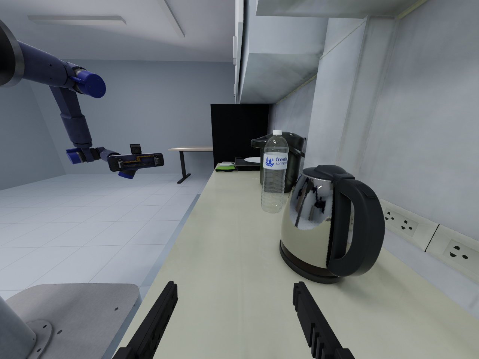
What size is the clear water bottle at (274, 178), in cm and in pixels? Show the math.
Actual size ≈ 29.6 cm
Endpoints: (272, 213), (277, 133)
Apparent size = √((277 - 272)² + (213 - 133)²) = 80 px
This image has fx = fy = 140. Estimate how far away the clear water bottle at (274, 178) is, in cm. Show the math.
Depth = focal length · actual size / apparent size = 140 · 29.6 / 80 = 51.8 cm
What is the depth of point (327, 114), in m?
0.499
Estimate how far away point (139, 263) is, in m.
1.173
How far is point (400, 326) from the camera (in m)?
0.233
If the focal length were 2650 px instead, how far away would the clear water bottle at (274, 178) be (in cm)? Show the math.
Depth = focal length · actual size / apparent size = 2650 · 29.6 / 80 = 980.5 cm
